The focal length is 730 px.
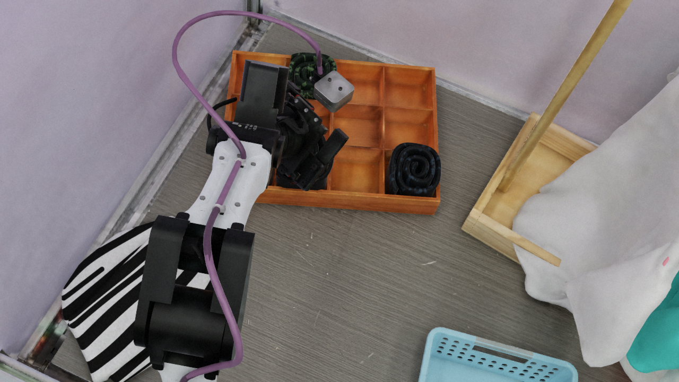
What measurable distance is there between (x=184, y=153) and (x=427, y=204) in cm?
40.9

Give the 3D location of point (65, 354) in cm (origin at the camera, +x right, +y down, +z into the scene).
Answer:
(-38.3, 22.8, 101.7)

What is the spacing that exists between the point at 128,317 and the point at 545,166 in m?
0.717

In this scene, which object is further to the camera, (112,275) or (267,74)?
(112,275)

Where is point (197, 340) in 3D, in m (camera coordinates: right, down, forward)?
(-0.127, 0.135, 0.653)

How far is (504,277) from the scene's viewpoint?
3.736 ft

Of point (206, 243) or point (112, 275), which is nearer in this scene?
point (206, 243)

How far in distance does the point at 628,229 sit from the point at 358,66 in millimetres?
516

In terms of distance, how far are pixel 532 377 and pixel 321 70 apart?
542 millimetres

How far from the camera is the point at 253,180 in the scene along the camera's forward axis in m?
0.761

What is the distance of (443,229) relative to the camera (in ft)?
3.830

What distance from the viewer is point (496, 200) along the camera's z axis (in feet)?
3.930

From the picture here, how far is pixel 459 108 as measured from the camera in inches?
50.49

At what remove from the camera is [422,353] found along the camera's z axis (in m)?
1.069

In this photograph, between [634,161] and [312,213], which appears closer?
[634,161]

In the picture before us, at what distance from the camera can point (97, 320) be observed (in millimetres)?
1016

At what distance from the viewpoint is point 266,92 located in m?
0.882
